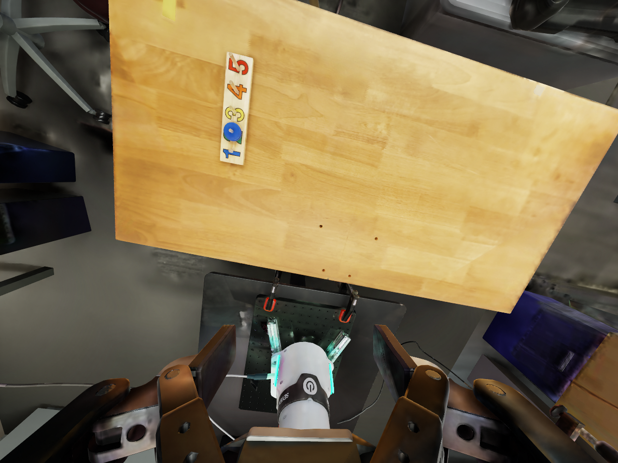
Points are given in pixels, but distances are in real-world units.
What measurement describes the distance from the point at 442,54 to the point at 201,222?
0.686 metres

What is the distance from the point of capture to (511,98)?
0.453 meters

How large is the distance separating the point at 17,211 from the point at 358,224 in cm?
158.8

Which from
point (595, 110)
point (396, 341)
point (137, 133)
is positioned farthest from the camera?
point (595, 110)

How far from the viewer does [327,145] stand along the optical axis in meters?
0.463

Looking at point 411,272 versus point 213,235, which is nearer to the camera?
point 213,235

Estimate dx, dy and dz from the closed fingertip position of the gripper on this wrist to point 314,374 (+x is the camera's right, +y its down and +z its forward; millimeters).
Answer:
(15, 288, 345)

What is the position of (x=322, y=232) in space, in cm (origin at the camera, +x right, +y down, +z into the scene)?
(3.7, 0.2, 52.2)

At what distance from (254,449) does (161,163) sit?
571 millimetres

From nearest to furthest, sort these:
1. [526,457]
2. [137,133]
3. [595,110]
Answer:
1. [526,457]
2. [137,133]
3. [595,110]

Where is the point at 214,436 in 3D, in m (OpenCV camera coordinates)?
(-0.024, 0.053, 0.049)

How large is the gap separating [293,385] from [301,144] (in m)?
0.568

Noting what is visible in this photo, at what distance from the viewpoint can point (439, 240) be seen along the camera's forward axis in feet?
1.788

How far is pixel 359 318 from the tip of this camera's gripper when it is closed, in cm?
53.8

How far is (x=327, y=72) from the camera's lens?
0.422m

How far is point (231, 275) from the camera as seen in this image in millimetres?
549

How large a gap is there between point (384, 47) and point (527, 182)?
0.505 metres

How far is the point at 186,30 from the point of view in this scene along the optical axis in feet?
1.286

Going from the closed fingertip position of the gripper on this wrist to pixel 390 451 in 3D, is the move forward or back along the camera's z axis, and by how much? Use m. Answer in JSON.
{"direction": "back", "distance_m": 0.086}

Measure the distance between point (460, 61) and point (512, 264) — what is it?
57.0 centimetres

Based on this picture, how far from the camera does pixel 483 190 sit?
20.12 inches

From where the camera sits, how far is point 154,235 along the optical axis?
50.4cm

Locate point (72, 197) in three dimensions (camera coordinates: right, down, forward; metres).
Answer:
(-1.410, -0.200, 1.143)

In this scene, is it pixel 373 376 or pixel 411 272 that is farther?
pixel 373 376

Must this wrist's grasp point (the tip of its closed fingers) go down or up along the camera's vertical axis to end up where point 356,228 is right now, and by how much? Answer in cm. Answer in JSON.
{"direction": "up", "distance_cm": 7.5}

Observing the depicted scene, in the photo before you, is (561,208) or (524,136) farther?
(561,208)

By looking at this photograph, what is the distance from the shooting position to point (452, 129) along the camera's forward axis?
1.530 ft
